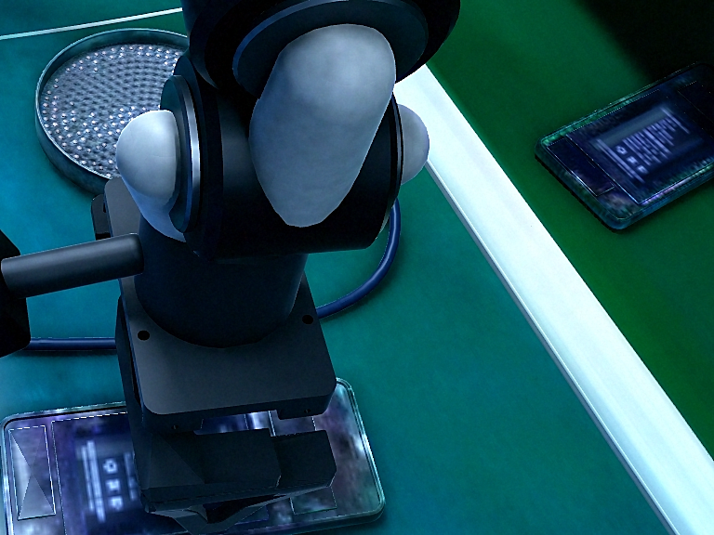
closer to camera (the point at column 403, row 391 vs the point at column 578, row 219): The point at column 403, row 391
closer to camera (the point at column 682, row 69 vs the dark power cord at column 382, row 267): The dark power cord at column 382, row 267
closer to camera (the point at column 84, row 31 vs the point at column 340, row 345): The point at column 340, row 345
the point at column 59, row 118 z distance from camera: 62.2 cm
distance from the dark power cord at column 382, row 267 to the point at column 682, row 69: 27.4 cm
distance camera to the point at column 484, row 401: 57.7 cm
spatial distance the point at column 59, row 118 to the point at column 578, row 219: 28.9 cm
